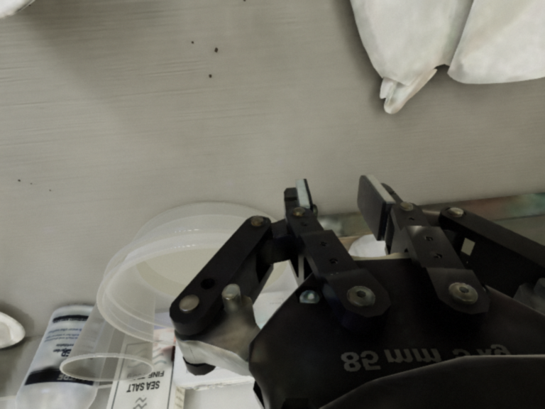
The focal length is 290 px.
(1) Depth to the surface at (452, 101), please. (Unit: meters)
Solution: Around 0.274 m
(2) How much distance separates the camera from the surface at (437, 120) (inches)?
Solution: Around 11.3 in
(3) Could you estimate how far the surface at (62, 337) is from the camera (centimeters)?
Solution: Around 43.8 cm
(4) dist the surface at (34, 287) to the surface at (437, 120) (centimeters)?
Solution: Around 58.6 cm
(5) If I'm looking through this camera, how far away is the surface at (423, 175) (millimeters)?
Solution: Around 341 mm
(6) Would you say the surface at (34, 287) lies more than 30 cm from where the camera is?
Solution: Yes
